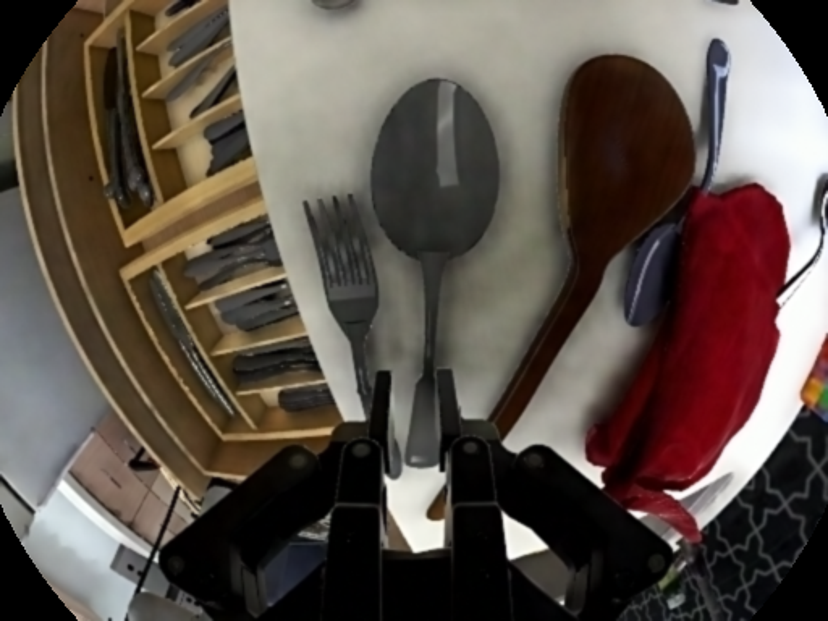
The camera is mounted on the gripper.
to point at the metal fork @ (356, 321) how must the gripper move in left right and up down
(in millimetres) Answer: left: 24 and up: 25
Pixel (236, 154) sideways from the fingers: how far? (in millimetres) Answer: left: 177
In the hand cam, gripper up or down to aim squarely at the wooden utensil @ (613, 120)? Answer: up
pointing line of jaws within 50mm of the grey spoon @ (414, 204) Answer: no
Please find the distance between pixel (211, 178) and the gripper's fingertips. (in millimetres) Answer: 259
